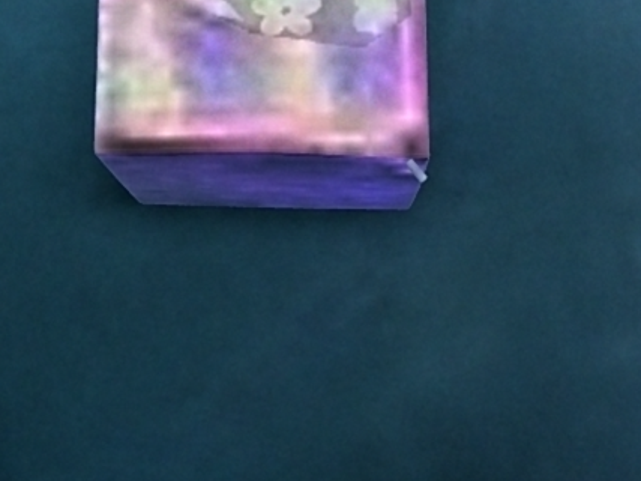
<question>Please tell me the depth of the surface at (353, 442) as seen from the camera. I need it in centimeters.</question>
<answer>18.0 cm</answer>
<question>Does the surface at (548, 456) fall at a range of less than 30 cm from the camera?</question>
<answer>Yep</answer>
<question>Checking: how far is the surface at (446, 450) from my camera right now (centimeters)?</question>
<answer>17.9 cm</answer>
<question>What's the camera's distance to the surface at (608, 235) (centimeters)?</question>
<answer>18.6 cm</answer>
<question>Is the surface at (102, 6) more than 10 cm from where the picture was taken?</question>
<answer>Yep</answer>
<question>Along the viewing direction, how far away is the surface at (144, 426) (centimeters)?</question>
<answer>18.2 cm</answer>
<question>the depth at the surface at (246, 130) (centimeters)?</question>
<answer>14.9 cm</answer>
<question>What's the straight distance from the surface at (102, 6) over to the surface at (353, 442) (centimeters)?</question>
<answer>9.2 cm</answer>
